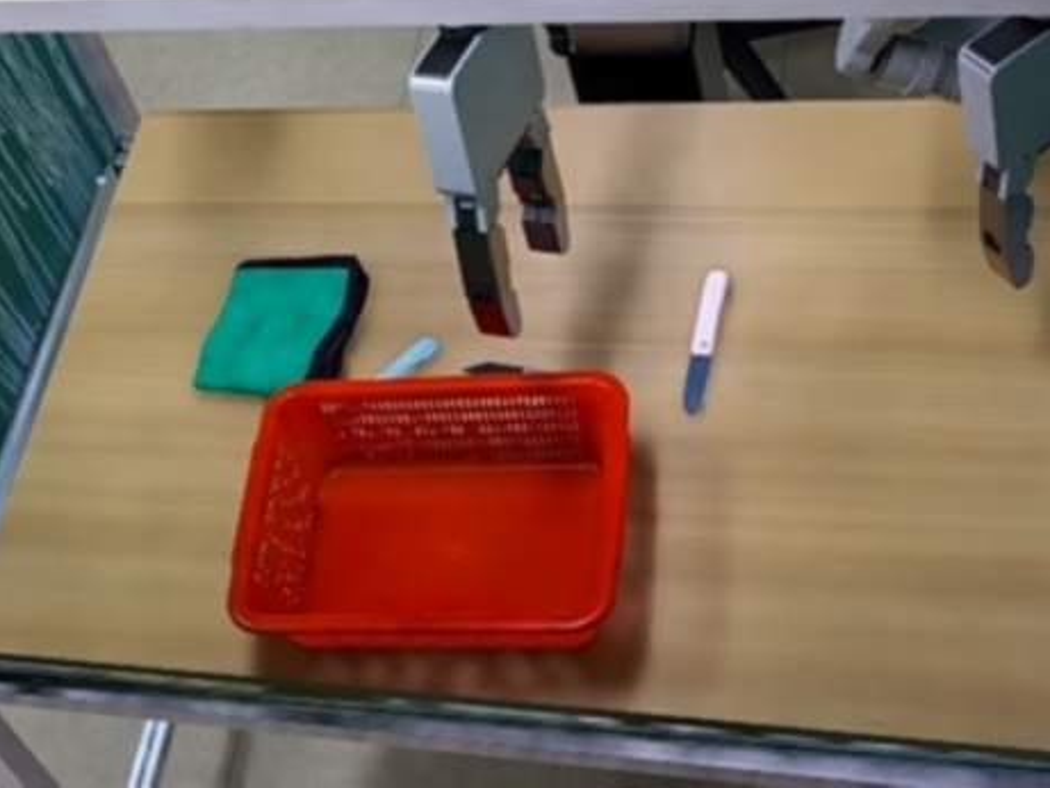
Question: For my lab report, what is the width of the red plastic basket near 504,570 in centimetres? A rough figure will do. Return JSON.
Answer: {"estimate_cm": 25}

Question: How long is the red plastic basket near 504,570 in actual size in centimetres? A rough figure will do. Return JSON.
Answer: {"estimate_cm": 36}

